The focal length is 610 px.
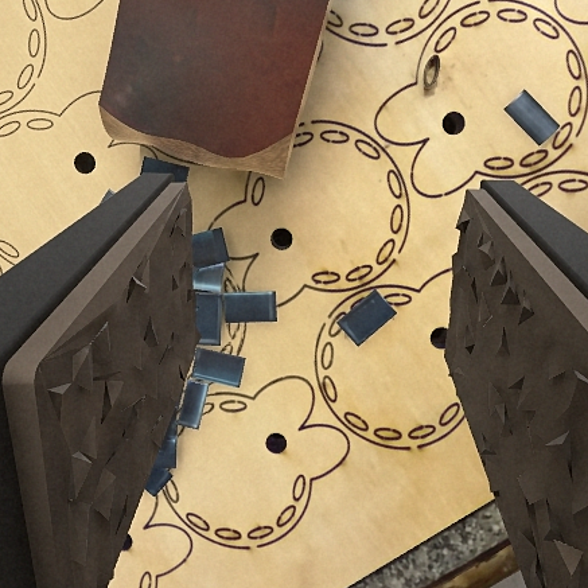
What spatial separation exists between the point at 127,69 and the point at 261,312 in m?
0.13

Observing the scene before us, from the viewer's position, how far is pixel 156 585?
0.33 metres

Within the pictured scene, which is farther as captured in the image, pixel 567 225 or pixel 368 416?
pixel 368 416

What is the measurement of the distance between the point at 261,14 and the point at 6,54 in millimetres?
146

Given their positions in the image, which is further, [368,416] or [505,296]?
[368,416]

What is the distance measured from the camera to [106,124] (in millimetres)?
229

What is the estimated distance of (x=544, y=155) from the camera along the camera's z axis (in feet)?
0.93

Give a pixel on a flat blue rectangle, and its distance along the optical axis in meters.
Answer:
(368, 319), 0.298 meters

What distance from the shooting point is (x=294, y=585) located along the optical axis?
325 mm

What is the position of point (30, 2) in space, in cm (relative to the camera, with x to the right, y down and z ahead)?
(-12.5, -13.8, 27.7)

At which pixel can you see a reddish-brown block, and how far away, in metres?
(224, 0), 0.209 metres

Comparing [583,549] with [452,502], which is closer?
[583,549]

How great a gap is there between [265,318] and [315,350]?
29 mm

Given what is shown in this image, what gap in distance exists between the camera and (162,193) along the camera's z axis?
71mm

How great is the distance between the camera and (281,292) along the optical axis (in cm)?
29.8

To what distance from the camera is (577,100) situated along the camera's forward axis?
27.9cm

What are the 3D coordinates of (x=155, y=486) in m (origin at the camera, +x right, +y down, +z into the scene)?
(-0.070, 0.096, 0.315)

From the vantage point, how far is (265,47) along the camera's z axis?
21.2 cm

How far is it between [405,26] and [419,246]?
102 millimetres
